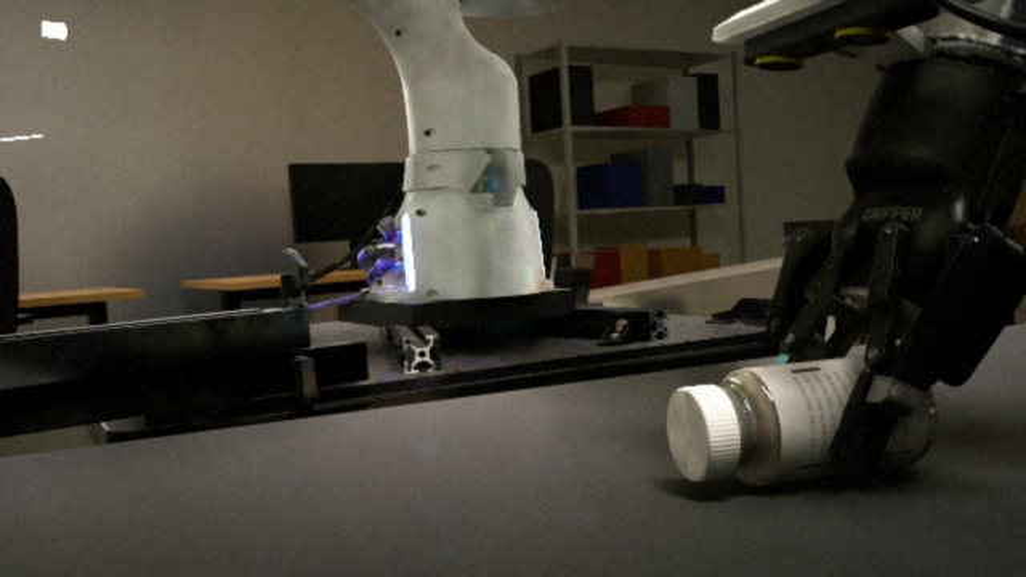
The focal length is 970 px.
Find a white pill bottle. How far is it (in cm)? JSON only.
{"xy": [776, 441], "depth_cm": 39.4}
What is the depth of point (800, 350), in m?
0.453
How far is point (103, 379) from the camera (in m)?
0.625
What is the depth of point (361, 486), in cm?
45.7
